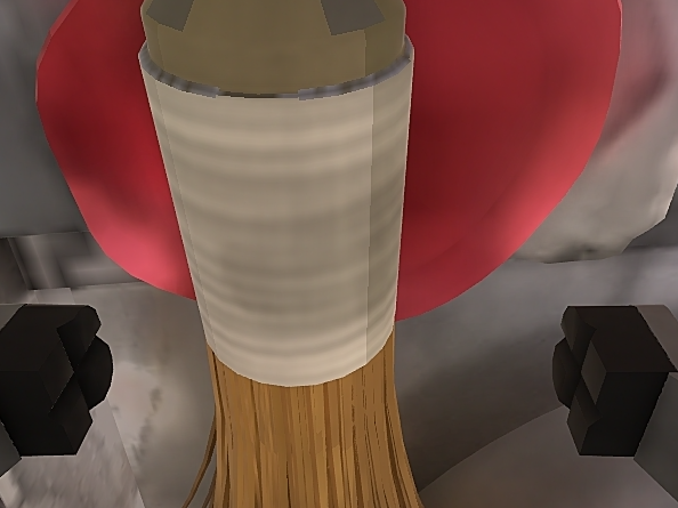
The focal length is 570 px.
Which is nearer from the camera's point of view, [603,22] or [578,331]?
[578,331]

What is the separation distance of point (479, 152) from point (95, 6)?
91 millimetres

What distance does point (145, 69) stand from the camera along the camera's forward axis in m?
0.097

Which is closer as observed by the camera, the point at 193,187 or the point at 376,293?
the point at 193,187

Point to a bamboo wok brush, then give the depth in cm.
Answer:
[268,191], 9.7 cm

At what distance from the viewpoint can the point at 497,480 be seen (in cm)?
26.4

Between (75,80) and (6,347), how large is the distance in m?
0.069

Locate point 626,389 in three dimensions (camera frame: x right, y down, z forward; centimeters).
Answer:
(3.9, 1.9, 7.6)

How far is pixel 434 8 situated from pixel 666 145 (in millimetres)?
76

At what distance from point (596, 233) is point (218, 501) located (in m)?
0.146

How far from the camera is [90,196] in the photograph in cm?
14.6

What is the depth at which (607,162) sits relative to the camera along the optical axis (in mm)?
149

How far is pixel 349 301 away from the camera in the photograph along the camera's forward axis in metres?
0.119

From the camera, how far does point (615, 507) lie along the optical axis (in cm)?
22.9

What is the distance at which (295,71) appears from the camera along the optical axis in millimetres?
87

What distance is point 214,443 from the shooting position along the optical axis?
20.2 centimetres

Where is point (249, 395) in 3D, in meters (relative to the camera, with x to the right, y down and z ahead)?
(-0.022, 0.035, 0.141)
